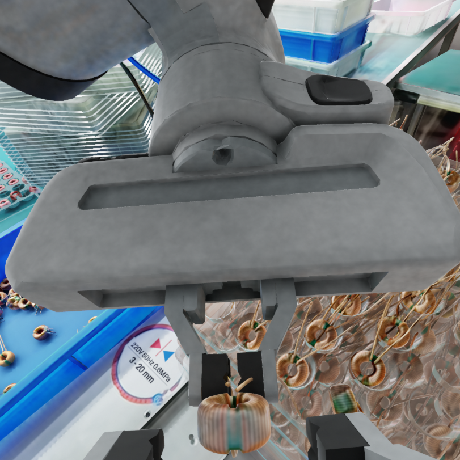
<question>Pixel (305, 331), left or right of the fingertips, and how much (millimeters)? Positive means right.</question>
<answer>+51</answer>
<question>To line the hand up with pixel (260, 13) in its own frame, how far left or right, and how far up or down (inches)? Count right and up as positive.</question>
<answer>+0.6, +7.3</answer>
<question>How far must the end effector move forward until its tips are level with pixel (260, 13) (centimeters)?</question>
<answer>7.3</answer>
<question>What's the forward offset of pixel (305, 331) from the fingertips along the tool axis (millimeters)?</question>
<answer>127</answer>
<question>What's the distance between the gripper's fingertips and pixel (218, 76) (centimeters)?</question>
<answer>15.0</answer>
